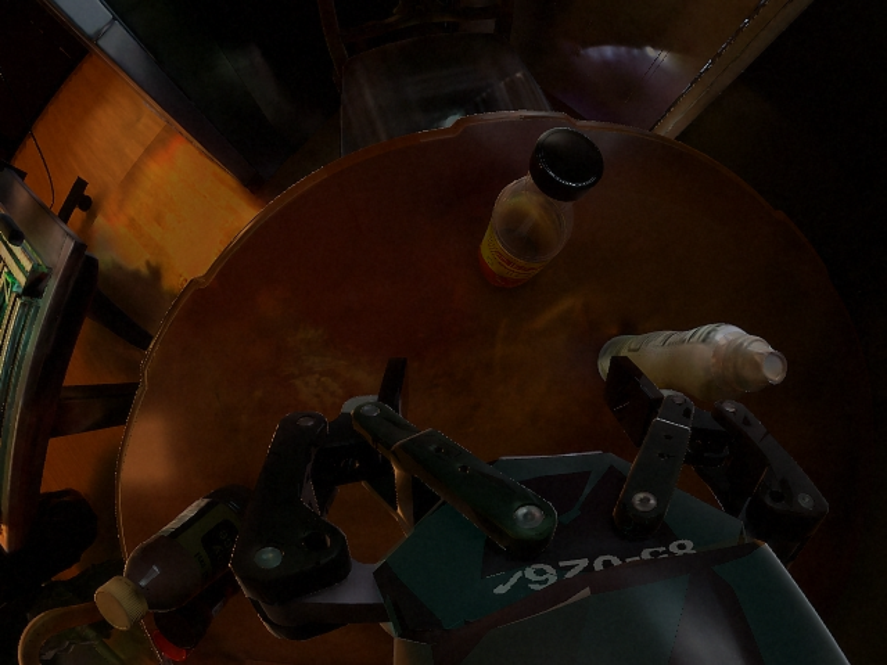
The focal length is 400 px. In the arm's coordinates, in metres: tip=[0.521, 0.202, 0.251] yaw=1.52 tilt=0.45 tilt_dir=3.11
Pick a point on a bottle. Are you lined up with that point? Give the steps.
Bottle: pixel (523, 233)
Spot straight below the gripper: (469, 363)
Gap right in the picture: about 0.022 m
Gap up in the picture: about 0.079 m
Picture right, in the arm's axes = (cos(yaw), sin(yaw)) = (cos(1.52), sin(1.52)) = (0.051, 0.999)
Picture up, in the arm's axes = (-sin(yaw), cos(yaw)) = (-0.999, 0.051)
Move = gap right * picture right + gap up * picture up = 0.022 * (0.051, 0.999) + 0.079 * (-0.999, 0.051) = (-0.078, 0.026) m
Target = tip + move = (0.521, 0.202) + (-0.078, 0.026) = (0.443, 0.228) m
Length of the move = sqrt((-0.078)^2 + 0.026^2) = 0.082 m
Lined up (within 0.02 m)? 0.082 >= 0.02, so no
